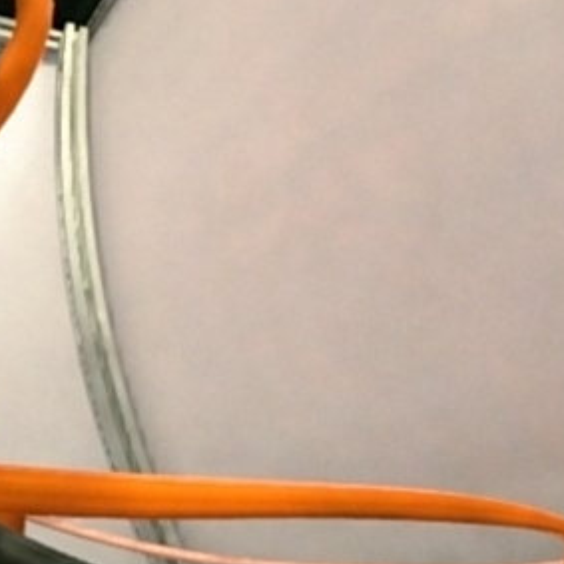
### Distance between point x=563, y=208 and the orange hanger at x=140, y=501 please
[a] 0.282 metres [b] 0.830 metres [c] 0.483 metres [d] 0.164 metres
[d]

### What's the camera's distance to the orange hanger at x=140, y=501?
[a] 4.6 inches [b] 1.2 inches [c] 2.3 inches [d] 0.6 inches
[c]

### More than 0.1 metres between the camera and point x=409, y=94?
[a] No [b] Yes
[b]

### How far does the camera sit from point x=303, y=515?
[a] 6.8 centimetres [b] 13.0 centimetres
[a]

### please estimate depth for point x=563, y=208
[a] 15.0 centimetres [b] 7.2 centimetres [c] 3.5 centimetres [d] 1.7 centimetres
[a]

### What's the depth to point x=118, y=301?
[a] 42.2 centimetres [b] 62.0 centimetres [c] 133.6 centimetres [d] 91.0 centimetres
[a]

